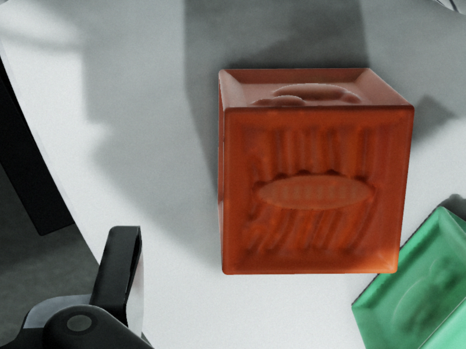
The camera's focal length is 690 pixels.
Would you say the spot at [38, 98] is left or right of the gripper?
Left

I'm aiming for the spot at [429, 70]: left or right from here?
Right

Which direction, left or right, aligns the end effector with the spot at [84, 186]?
Left

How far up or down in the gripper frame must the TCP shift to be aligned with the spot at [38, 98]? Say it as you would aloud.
Up one centimetre

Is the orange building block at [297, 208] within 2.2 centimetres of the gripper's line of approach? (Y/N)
Y

